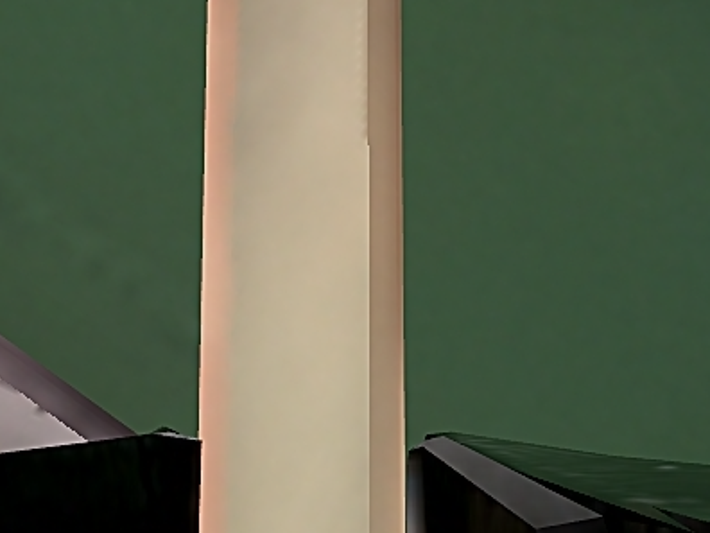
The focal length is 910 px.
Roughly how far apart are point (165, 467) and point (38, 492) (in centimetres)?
2.5

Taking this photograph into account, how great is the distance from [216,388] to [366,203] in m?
0.021

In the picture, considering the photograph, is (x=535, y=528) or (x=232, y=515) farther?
(x=232, y=515)

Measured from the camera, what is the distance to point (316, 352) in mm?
75

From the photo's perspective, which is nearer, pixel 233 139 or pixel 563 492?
pixel 563 492

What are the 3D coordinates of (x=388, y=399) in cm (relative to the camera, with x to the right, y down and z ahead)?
(0.3, 1.1, 7.8)

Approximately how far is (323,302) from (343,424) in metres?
0.010

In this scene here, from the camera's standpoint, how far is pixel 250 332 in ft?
0.248

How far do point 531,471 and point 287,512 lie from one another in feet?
0.120

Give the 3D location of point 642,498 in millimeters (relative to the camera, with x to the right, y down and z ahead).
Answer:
(9, 7, 29)

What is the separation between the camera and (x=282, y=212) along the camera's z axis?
76 millimetres

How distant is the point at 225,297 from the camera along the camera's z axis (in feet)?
0.255

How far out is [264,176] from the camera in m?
0.077

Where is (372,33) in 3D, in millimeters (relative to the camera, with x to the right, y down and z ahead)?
(1, -21, 82)

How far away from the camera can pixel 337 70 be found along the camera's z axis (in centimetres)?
7.9

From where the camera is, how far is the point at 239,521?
0.241 feet

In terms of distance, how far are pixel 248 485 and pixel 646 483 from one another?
46 millimetres

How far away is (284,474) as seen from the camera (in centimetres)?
7.3

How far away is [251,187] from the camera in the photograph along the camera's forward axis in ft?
0.255

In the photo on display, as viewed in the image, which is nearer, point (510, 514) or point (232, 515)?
point (510, 514)
